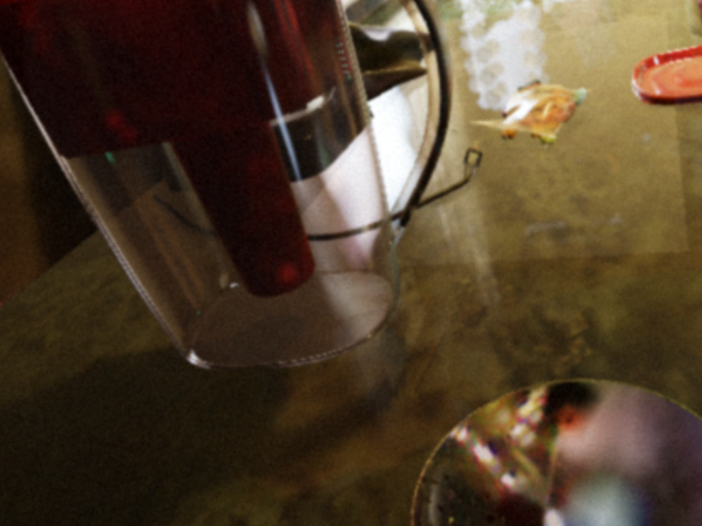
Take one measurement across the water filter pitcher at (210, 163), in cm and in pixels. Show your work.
Physical span ≈ 21.6 cm
Edges: (69, 184), (446, 130)
Span in the image = √((446 − 69)² + (184 − 130)²) = 381 px
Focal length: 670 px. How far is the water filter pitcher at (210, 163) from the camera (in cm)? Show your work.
Distance from the camera = focal length × physical span ÷ span in the image = 670 × 21.6 ÷ 381 = 38.0 cm
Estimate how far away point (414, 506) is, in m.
0.26
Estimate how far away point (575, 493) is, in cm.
29.9
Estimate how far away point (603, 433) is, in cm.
29.7
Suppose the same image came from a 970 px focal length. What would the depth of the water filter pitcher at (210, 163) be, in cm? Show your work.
Distance from the camera = focal length × physical span ÷ span in the image = 970 × 21.6 ÷ 381 = 55.0 cm
